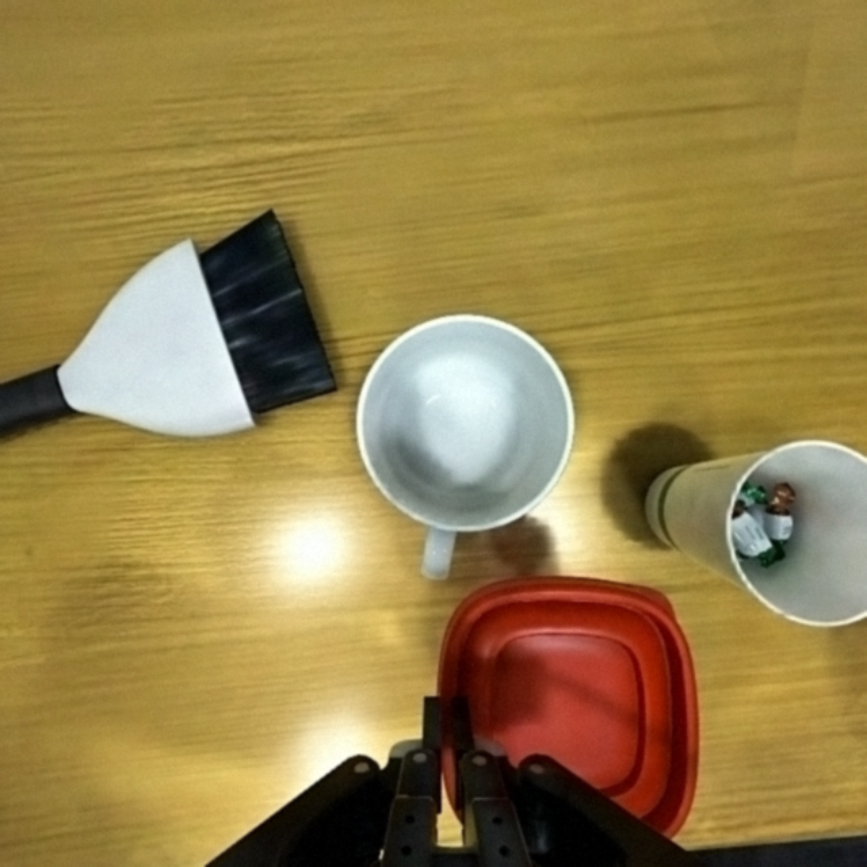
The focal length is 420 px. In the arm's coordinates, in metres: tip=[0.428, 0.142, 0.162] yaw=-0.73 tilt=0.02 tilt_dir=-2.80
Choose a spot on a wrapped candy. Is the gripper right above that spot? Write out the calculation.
Wrapped candy: at (749, 534)
Where the gripper would land: (442, 617)
Gap right in the picture: about 0.184 m
Gap up in the picture: about 0.071 m
Picture right, in the arm's axes = (cos(yaw), sin(yaw)) = (cos(-0.73), sin(-0.73)) = (0.745, -0.667)
Picture up, in the arm's axes = (-sin(yaw), cos(yaw)) = (0.667, 0.745)
Move = gap right * picture right + gap up * picture up = 0.184 * (0.745, -0.667) + 0.071 * (0.667, 0.745) = (0.184, -0.070) m
Goal = tip + move = (0.428, 0.142) + (0.184, -0.070) = (0.612, 0.072) m
Distance to move = sqrt(0.184^2 + (-0.070)^2) = 0.197 m
Lined up (within 0.02 m)? 0.197 >= 0.02, so no
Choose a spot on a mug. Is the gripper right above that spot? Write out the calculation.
Mug: at (487, 384)
Where the gripper would land: (442, 617)
Gap right in the picture: about 0.032 m
Gap up in the picture: about 0.171 m
Picture right, in the arm's axes = (cos(yaw), sin(yaw)) = (cos(-0.73), sin(-0.73)) = (0.745, -0.667)
Picture up, in the arm's axes = (-sin(yaw), cos(yaw)) = (0.667, 0.745)
Move = gap right * picture right + gap up * picture up = 0.032 * (0.745, -0.667) + 0.171 * (0.667, 0.745) = (0.138, 0.106) m
Goal = tip + move = (0.428, 0.142) + (0.138, 0.106) = (0.566, 0.248) m
Distance to move = sqrt(0.138^2 + 0.106^2) = 0.174 m
Lined up (within 0.02 m)? 0.174 >= 0.02, so no
